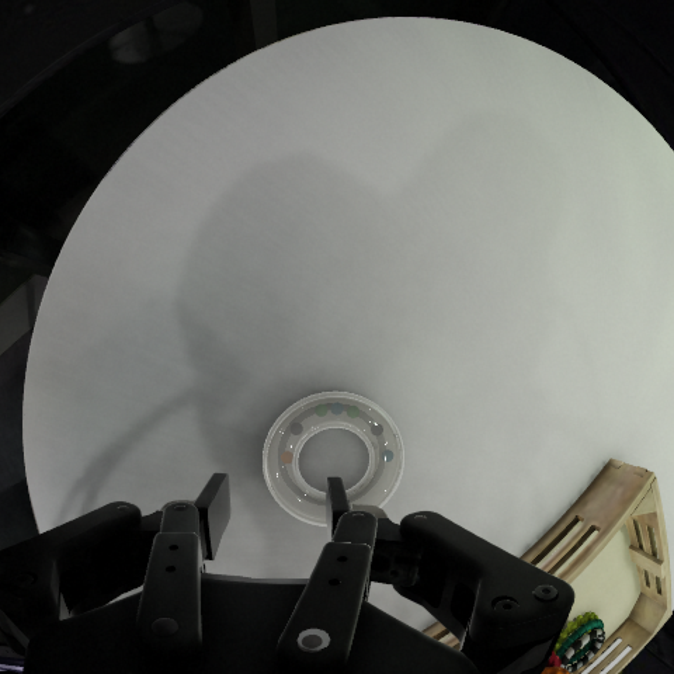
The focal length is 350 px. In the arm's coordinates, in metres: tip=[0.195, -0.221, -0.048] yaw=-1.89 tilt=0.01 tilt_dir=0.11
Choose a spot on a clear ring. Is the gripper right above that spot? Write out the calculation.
Clear ring: pixel (281, 462)
Spot straight below the gripper: (283, 470)
Error right in the image ≈ -0.002 m
Error up in the image ≈ 0.005 m
Image right, in the arm's axes = (cos(yaw), sin(yaw)) = (cos(-1.89), sin(-1.89)) = (-0.314, -0.949)
Image up, in the arm's axes = (-sin(yaw), cos(yaw)) = (0.949, -0.314)
Move = error right × image right + error up × image up = -0.002 × (-0.314, -0.949) + 0.005 × (0.949, -0.314) = (0.005, 0.000) m
Goal = tip + move = (0.195, -0.221) + (0.005, 0.000) = (0.200, -0.221) m
Distance to move = √(0.005² + 0.000²) = 0.005 m
Lined up (within 0.02 m)? 0.005 < 0.02, so yes
